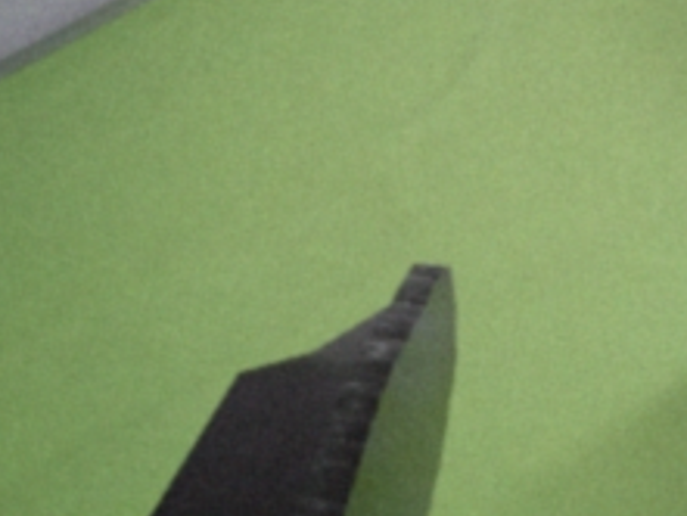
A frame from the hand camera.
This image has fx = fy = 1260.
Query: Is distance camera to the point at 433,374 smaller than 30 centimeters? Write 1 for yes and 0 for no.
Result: 1
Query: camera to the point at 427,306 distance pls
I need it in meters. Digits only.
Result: 0.118
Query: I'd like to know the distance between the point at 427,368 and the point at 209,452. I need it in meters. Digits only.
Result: 0.027
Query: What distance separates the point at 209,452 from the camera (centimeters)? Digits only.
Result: 9.7
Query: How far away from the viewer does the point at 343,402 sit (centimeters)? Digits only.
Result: 9.6
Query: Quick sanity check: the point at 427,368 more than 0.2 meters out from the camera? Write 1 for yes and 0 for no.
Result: 0
